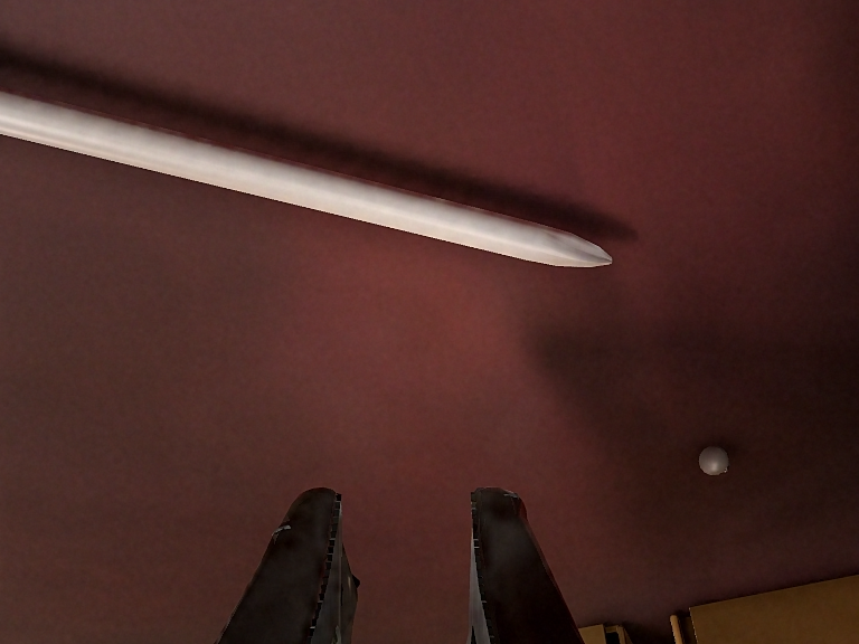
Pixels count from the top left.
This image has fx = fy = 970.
Is the small screw at (717, 463) leftward or rightward of the gripper? Answer: right
What forward advance puts the fingertips level with the surface at (610, 387) (metres)? Answer: 0.051 m
what's the side-to-side gap from the fingers to the screwdriver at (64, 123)
Use metres. Answer: left: 0.037 m
